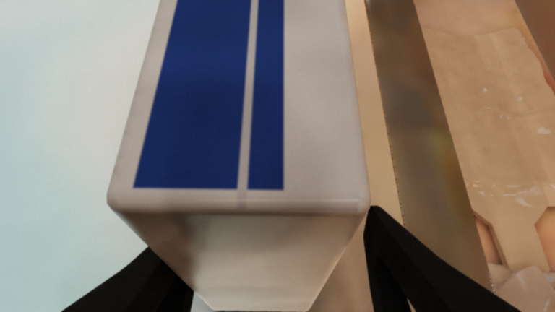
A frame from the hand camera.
From the camera, how far is the spot at (480,266) (cm)? Format: JSON
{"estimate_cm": 15.1}
Between the spot at (400,50) and the spot at (229,92), how far is it (cm)? Format: JSON
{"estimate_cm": 18.0}
Tell me the distance between the white carton seen at (280,157) and the spot at (530,27). Use cm. Format: JSON
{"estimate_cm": 192.1}
Which is nearer to the camera, would you say: the spot at (530,27) or the white carton seen at (280,157)? Format: JSON
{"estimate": "white carton seen at (280,157)"}
